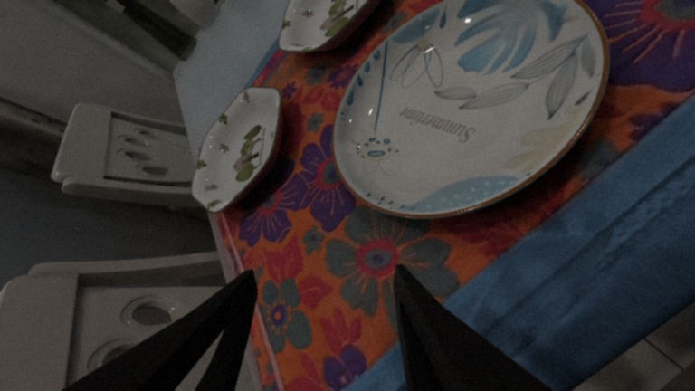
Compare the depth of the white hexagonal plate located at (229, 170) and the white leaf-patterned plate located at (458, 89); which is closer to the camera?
the white leaf-patterned plate

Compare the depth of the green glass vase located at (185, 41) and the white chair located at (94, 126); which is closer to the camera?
the white chair

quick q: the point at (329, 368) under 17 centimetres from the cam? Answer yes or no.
no

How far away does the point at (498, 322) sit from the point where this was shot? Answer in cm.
17.0 centimetres

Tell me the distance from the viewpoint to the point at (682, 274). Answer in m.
0.134 metres

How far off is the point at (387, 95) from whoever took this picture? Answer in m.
0.280 metres

